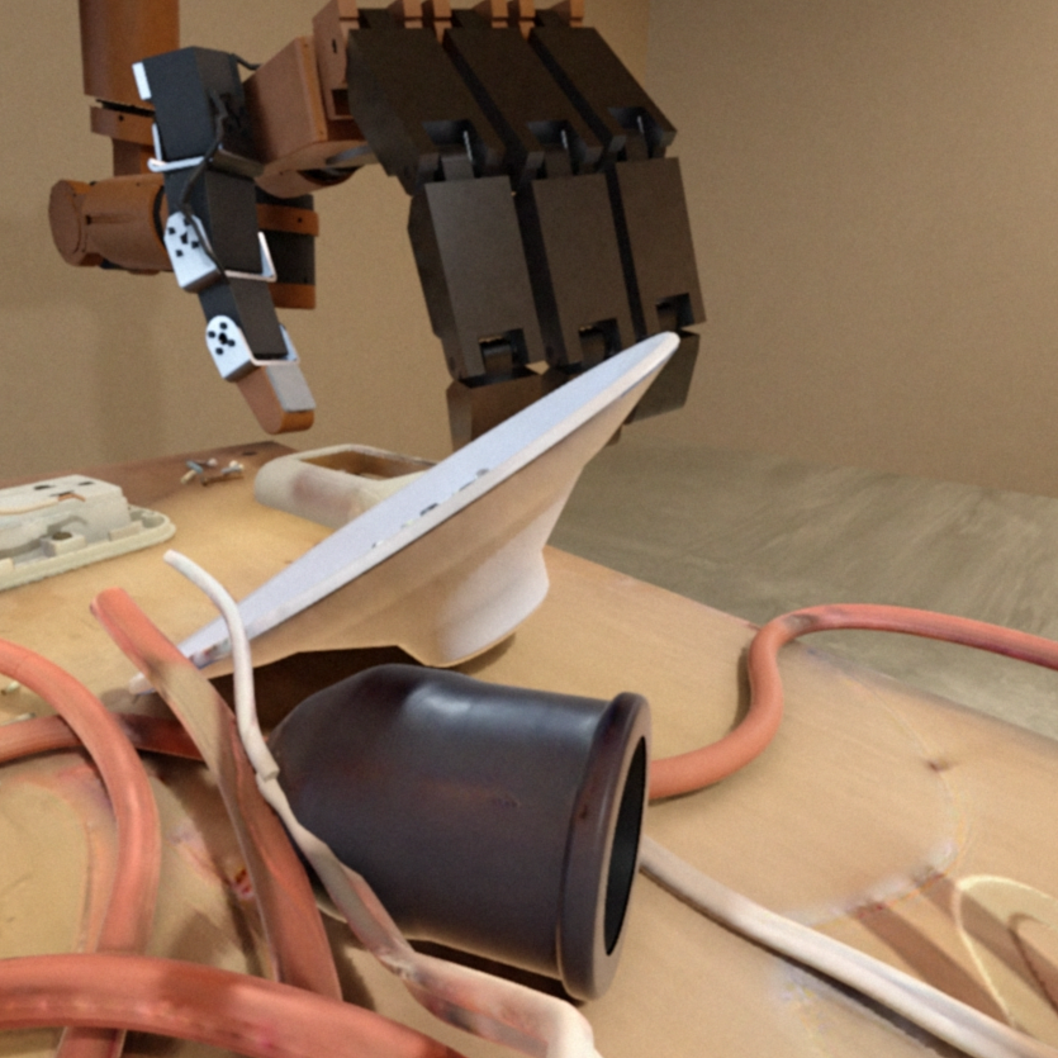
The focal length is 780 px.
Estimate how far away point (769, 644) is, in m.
0.204
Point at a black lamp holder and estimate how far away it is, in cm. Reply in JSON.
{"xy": [556, 828], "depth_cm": 9.5}
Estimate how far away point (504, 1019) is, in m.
0.067
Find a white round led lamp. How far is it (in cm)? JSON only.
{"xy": [373, 574], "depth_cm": 12.8}
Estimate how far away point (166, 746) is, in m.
0.162
